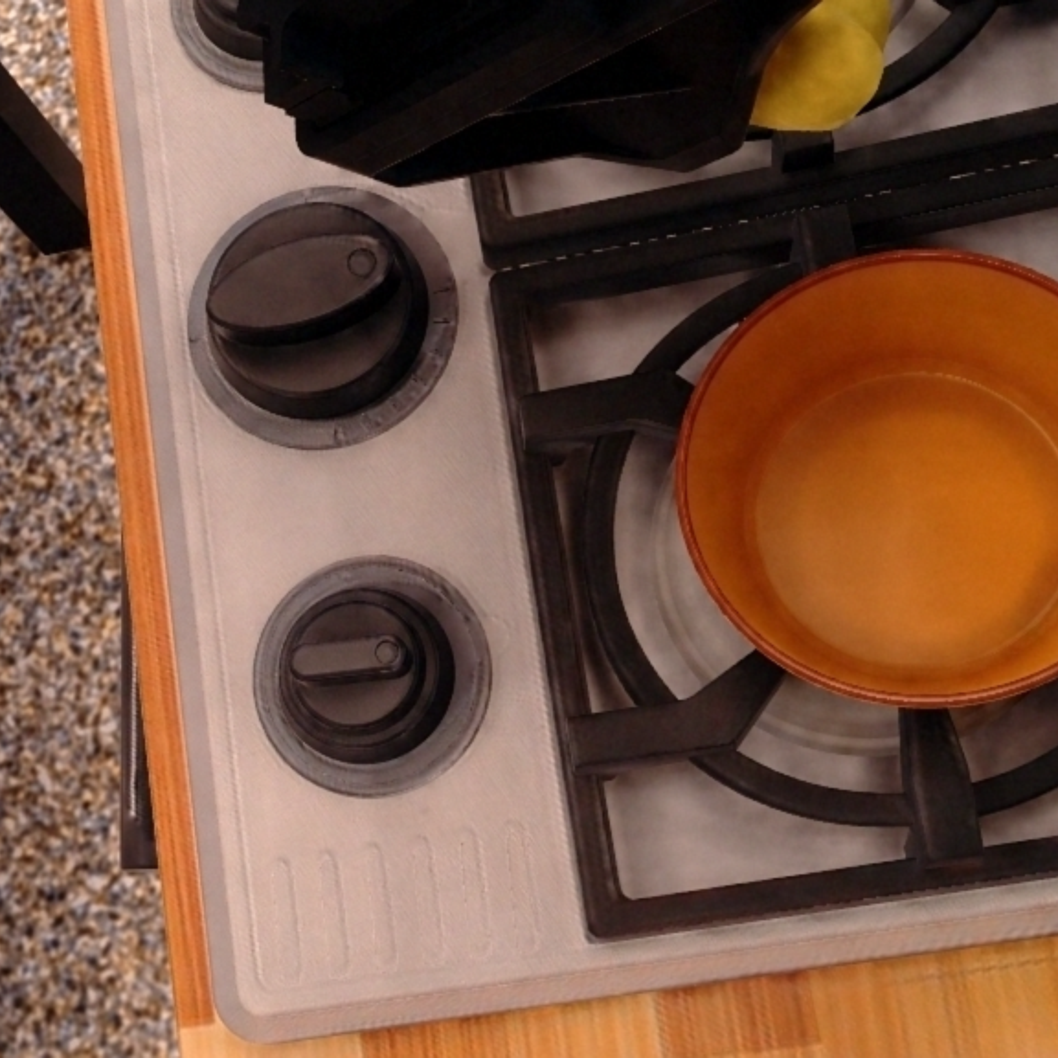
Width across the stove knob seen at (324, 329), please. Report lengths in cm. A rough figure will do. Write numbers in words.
five centimetres

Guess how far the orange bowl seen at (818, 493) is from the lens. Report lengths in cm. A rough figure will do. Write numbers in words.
thirty-seven centimetres

